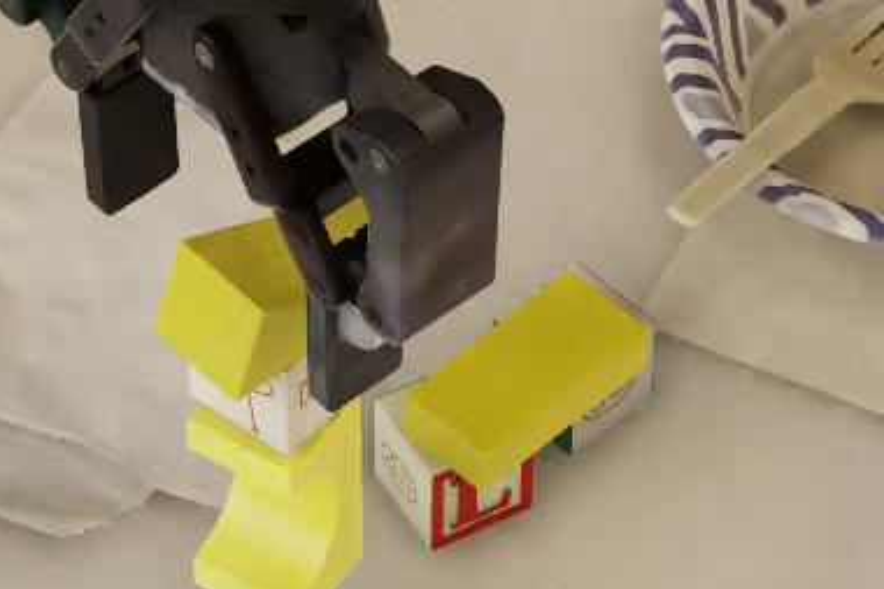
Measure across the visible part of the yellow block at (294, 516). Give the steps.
Real size ≈ 3.4 cm
Opposite edges: (219, 520), (362, 514)
Size in the image = √((362 - 219)² + (520 - 514)²) = 143 px
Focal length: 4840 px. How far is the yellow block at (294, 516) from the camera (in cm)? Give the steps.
Depth = focal length × real size / size in the image = 4840 × 3.4 / 143 = 115.1 cm
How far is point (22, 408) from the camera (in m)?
1.264
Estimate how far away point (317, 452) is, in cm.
110.6
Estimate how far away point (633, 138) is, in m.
1.326
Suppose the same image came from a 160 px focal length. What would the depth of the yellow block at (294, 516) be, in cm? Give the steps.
Depth = focal length × real size / size in the image = 160 × 3.4 / 143 = 3.8 cm
